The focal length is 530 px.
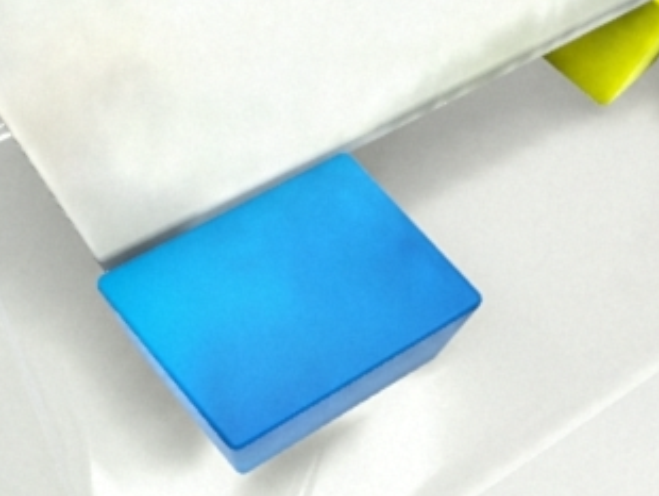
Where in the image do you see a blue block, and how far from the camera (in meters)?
(300, 277), 0.098 meters

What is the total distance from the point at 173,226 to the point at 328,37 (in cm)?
4.7

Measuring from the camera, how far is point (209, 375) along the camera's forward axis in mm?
87

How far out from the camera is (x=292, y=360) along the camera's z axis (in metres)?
0.090

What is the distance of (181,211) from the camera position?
99 mm

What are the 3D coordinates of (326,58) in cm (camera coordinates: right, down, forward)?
(-0.2, -3.6, 10.9)

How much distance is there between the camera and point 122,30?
91mm

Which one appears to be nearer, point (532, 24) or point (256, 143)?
point (256, 143)

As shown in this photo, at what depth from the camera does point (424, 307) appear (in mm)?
98

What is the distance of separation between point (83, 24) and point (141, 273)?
0.043 metres

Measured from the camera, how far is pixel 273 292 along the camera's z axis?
0.096m

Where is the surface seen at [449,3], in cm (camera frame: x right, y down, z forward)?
(2.2, -4.9, 11.9)

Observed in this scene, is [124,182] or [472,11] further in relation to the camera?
[472,11]

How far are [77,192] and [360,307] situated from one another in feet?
0.177

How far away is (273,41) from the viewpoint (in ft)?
0.339

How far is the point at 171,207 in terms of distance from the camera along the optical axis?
98mm

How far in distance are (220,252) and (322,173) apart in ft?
0.089
